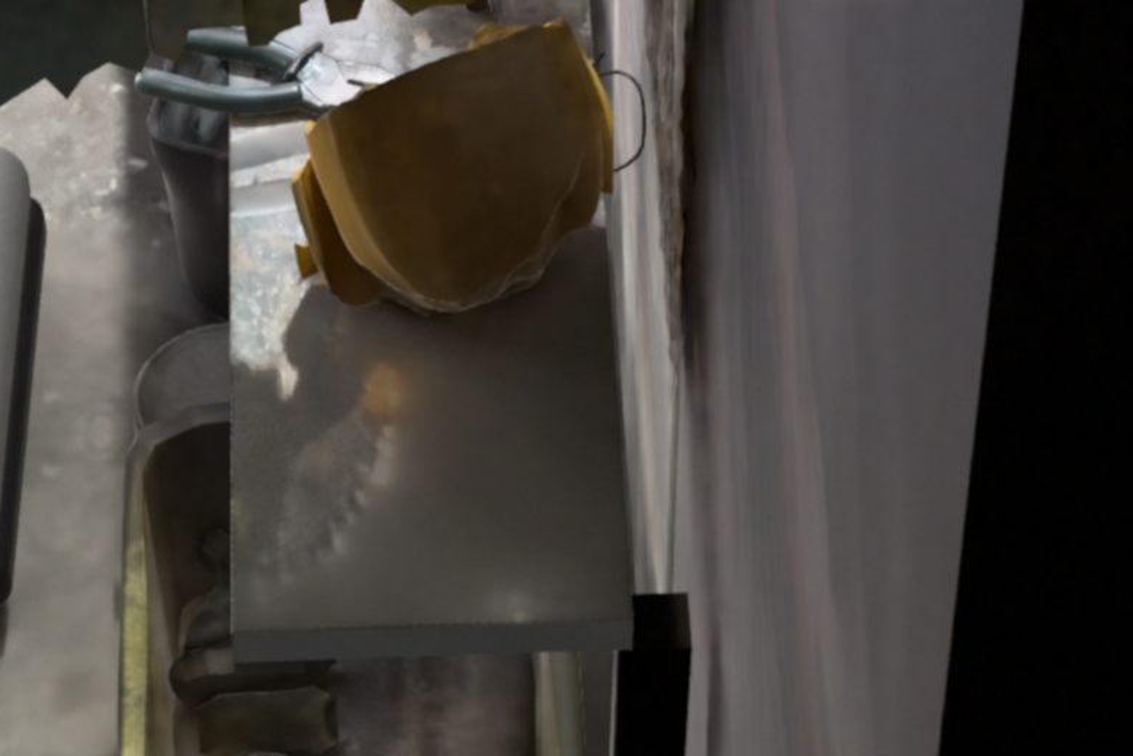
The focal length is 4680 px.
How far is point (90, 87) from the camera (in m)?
4.802
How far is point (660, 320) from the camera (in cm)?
380.0
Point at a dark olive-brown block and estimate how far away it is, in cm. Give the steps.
Position in the image: (286, 734)
Endpoints: (197, 727), (336, 719)
Apparent span = sqrt((336 - 197)^2 + (727 - 719)^2) = 139 px
Real span: about 12.3 cm
Distance from the camera = focal length * real span / apparent span = 4680 * 12.3 / 139 = 414.1 cm
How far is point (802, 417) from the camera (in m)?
2.438
